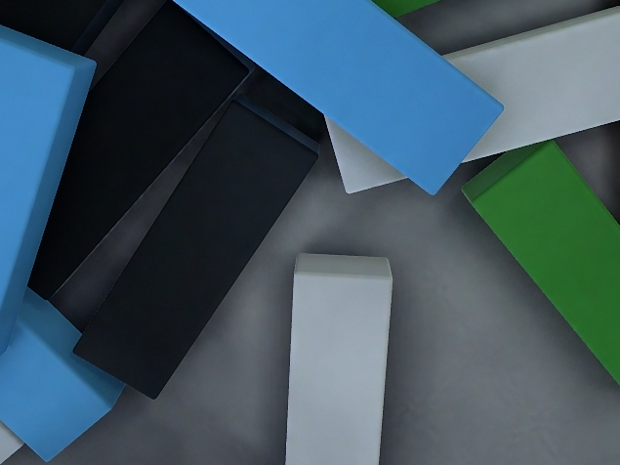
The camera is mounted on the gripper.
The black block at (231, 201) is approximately 16 mm in width.
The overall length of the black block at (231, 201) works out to 52 mm.
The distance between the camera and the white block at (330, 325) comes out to 119 mm.
